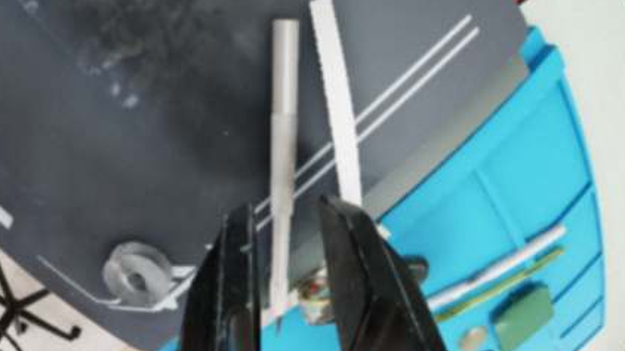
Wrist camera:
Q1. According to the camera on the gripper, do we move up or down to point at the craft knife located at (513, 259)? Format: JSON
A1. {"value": "down"}

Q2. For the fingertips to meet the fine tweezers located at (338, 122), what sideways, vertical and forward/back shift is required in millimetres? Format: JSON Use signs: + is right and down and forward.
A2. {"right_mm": 19, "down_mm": -23, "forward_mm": 13}

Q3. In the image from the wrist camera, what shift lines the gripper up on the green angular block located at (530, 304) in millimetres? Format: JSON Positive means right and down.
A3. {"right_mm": 187, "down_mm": 104}

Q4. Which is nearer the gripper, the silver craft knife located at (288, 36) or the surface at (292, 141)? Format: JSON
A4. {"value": "surface at (292, 141)"}

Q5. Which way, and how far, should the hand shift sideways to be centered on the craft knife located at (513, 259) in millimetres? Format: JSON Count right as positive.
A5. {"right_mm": 147}

